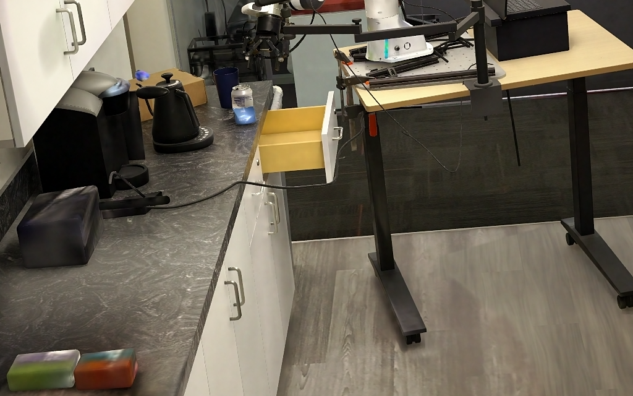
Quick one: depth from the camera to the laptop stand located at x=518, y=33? The laptop stand located at x=518, y=33 sits 4.53 m from the camera.
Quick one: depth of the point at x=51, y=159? The point at x=51, y=159 sits 3.81 m from the camera.
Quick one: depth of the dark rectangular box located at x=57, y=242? The dark rectangular box located at x=57, y=242 sits 3.40 m from the camera.
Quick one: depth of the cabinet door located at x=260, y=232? The cabinet door located at x=260, y=232 sits 4.22 m from the camera.
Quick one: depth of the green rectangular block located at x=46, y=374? The green rectangular block located at x=46, y=374 sits 2.83 m from the camera.
